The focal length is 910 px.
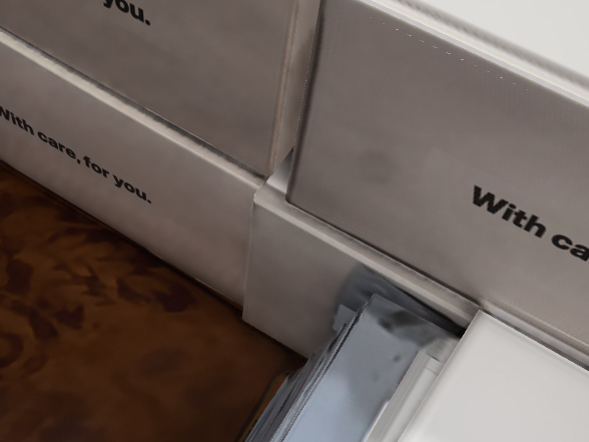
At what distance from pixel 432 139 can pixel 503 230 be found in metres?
0.030

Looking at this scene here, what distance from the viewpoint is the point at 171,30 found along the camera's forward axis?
24.0 cm

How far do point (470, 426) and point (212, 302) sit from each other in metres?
0.133

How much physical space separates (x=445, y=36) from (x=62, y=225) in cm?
21.1

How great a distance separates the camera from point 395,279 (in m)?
0.260

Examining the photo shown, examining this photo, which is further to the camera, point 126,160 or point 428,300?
point 126,160

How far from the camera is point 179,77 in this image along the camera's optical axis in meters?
0.254

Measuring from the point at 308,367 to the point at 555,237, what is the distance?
0.117 metres

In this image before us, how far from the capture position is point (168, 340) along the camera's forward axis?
334mm

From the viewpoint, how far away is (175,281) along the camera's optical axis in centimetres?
34.7

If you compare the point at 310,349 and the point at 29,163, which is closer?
the point at 310,349

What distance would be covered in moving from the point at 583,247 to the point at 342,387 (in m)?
0.075

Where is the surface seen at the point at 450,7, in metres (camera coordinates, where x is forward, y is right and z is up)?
(0.190, 0.032, 0.044)

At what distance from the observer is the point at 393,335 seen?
0.259 meters

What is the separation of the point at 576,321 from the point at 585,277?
1.9cm

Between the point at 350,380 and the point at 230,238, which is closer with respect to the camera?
the point at 350,380

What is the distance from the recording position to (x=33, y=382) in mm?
320

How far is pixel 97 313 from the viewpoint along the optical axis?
33.7 centimetres

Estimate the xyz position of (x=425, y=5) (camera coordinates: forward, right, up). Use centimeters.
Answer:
(19.0, 2.7, 4.4)

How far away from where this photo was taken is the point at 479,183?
0.216 metres

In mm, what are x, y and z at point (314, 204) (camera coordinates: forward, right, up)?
(257, 5, 5)

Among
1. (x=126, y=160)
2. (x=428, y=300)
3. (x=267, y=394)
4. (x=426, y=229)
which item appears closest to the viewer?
(x=426, y=229)

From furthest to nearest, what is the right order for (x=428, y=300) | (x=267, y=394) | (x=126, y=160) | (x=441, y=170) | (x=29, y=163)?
(x=29, y=163)
(x=267, y=394)
(x=126, y=160)
(x=428, y=300)
(x=441, y=170)
